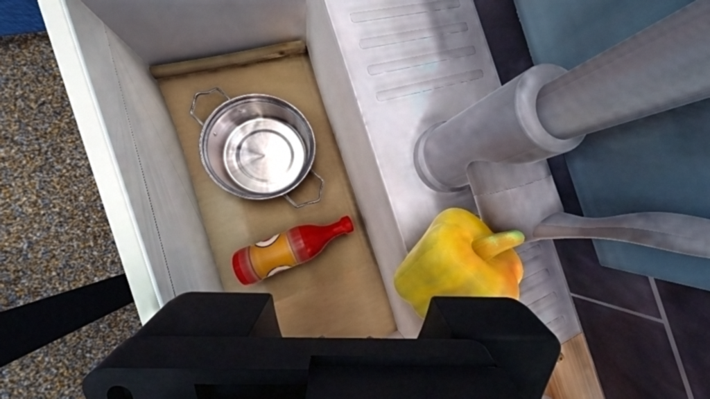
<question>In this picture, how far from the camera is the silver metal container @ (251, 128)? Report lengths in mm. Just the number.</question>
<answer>234</answer>
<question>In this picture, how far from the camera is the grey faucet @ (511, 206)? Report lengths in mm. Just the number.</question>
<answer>107</answer>
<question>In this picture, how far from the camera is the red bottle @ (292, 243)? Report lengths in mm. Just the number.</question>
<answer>197</answer>
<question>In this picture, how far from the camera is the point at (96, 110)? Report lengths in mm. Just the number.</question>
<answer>132</answer>
